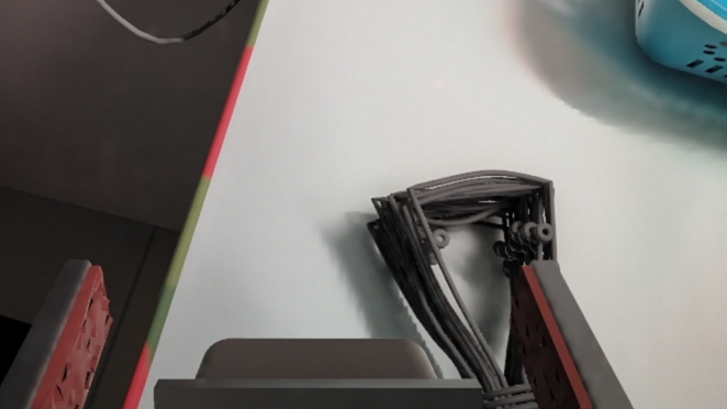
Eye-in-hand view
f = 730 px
(1) The point at (x=701, y=39) - right of the hand or not? (yes/no)
Solution: yes
(2) wrist cam: the point at (x=701, y=39) above or below the jaws' center line, how far
Solution: up 1.3 centimetres
(3) Measured only along the gripper's pointing direction, how far away from the fingertips is the point at (x=701, y=39)?
Solution: 12.6 centimetres
